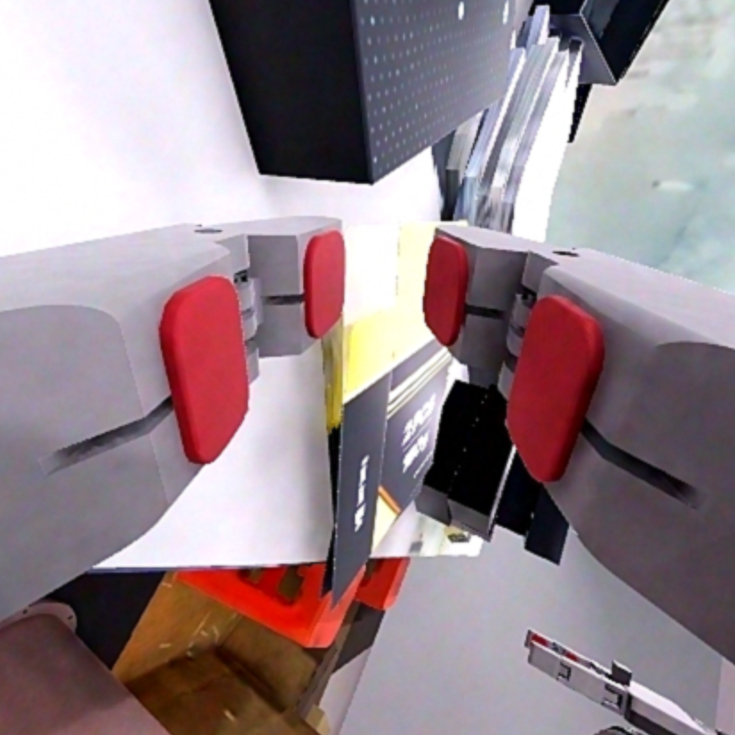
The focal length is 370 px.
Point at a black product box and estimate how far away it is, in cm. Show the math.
Pixel: (473, 505)
Edge pixels: (465, 451), (509, 466)
Span in pixels = sqrt((509 - 465)^2 + (466 - 451)^2) = 46 px
Actual span ≈ 5.4 cm
Depth = focal length * actual span / span in pixels = 370 * 5.4 / 46 = 43.4 cm
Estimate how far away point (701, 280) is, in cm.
100.2
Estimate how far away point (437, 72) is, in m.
0.147
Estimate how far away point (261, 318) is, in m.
0.101
